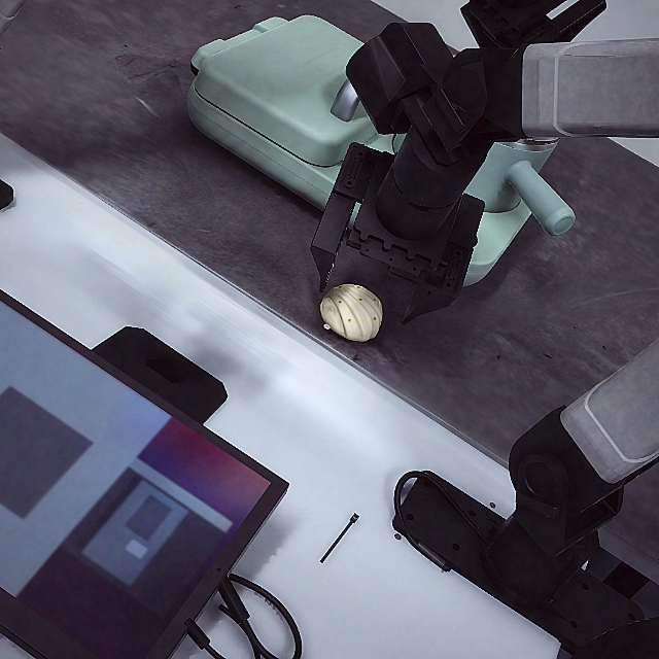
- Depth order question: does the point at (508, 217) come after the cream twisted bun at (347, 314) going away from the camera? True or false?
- true
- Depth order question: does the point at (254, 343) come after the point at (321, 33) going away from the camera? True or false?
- false
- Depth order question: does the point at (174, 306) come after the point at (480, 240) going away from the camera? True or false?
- false
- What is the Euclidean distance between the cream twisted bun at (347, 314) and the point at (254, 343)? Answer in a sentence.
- Measured point to point, the cream twisted bun at (347, 314) and the point at (254, 343) are 9 centimeters apart.
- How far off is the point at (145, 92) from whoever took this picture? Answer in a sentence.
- The distance from the camera to the point at (145, 92) is 101 centimeters.
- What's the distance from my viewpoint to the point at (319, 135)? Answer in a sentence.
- The point at (319, 135) has a depth from the camera of 90 centimeters.
